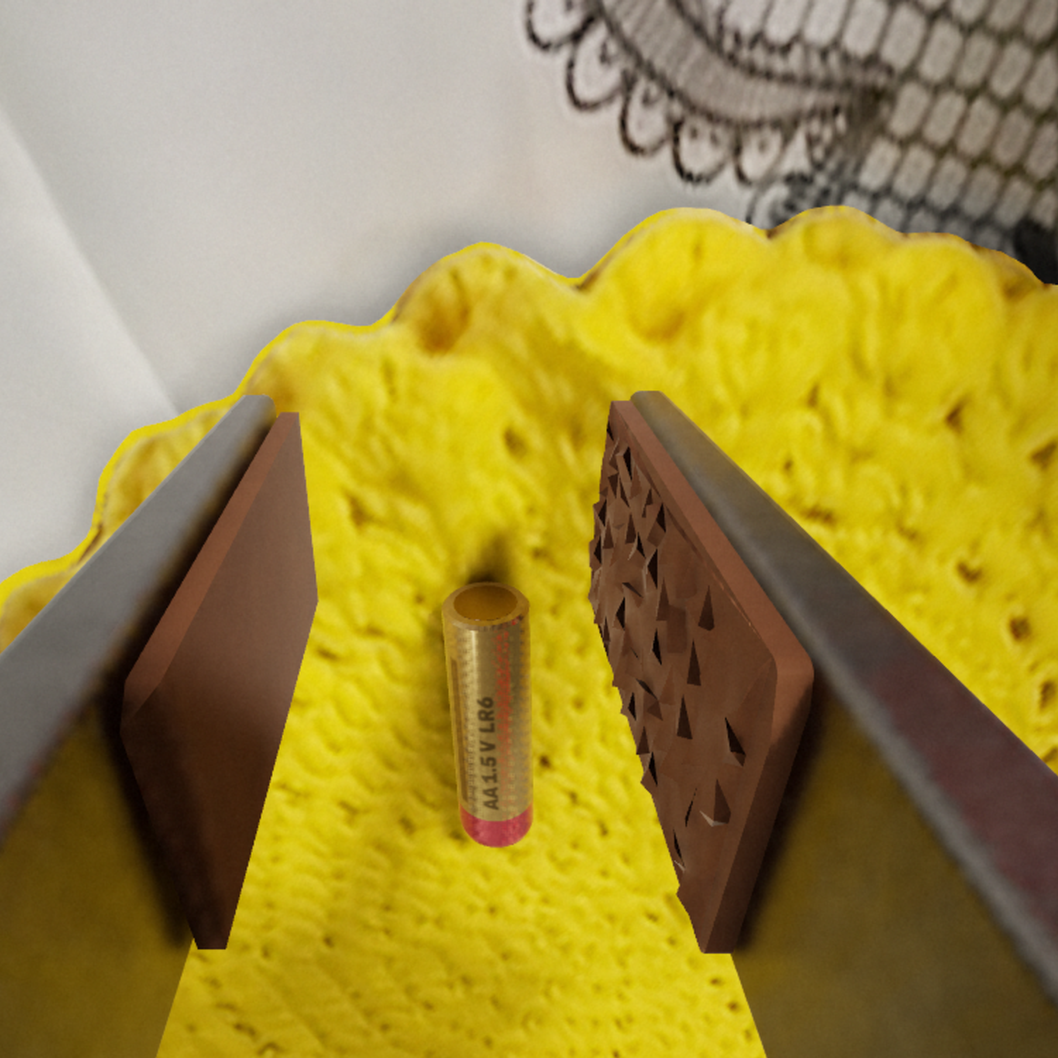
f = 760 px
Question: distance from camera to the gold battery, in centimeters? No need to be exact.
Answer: 13 cm.

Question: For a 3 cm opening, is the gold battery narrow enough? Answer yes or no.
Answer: Yes.

